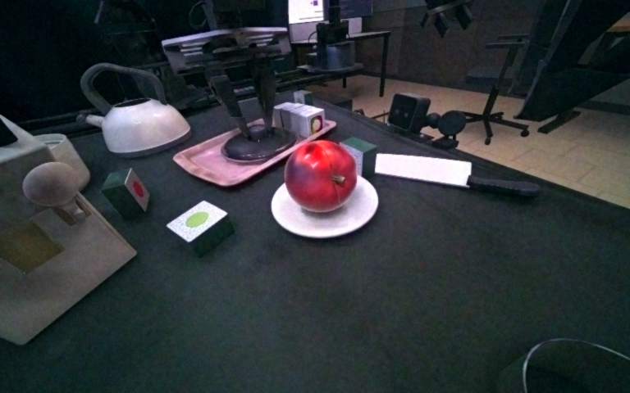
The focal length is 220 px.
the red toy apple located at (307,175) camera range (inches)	6.6
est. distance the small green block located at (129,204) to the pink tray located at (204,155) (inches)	5.2
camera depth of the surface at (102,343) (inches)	5.3
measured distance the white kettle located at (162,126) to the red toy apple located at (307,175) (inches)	12.2
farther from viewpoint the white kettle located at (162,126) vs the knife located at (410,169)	white kettle
